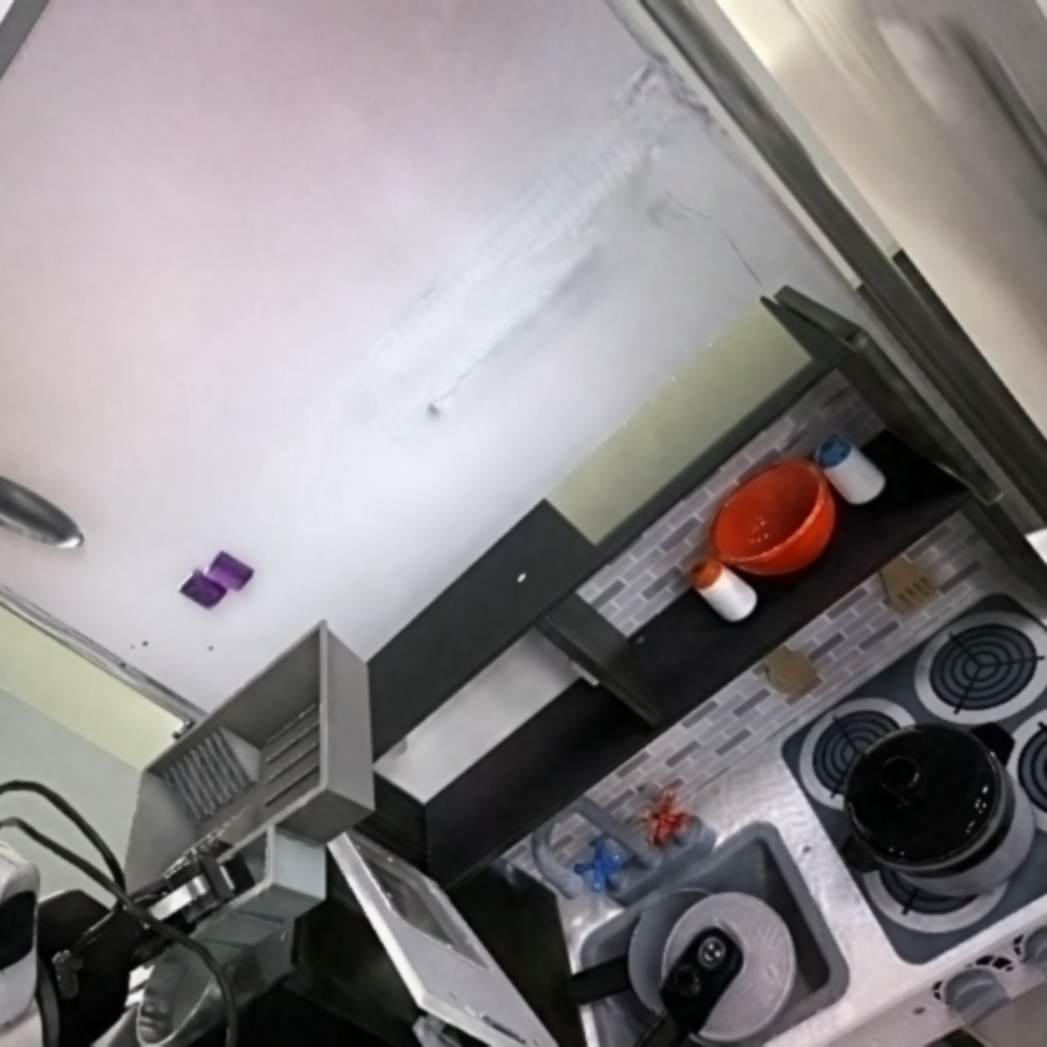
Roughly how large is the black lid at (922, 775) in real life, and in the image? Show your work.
Actual size ≈ 11.0 cm
Opposite edges: (922, 725), (922, 863)
Size in the image = 863 - 725 = 138 px
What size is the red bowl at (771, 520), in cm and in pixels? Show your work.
Actual size ≈ 10.3 cm
Opposite edges: (714, 517), (834, 517)
Size in the image = 834 - 714 = 120 px
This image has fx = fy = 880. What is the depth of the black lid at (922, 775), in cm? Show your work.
Distance from the camera = focal length * actual size / size in the image = 880 * 11.0 / 138 = 70.1 cm
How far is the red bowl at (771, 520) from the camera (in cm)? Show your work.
Distance from the camera = focal length * actual size / size in the image = 880 * 10.3 / 120 = 75.5 cm
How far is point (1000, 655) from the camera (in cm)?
78.3
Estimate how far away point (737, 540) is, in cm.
77.7
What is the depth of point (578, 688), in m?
0.87
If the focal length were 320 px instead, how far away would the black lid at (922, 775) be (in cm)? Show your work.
Distance from the camera = focal length * actual size / size in the image = 320 * 11.0 / 138 = 25.5 cm
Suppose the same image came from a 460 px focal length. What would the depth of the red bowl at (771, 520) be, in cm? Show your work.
Distance from the camera = focal length * actual size / size in the image = 460 * 10.3 / 120 = 39.5 cm
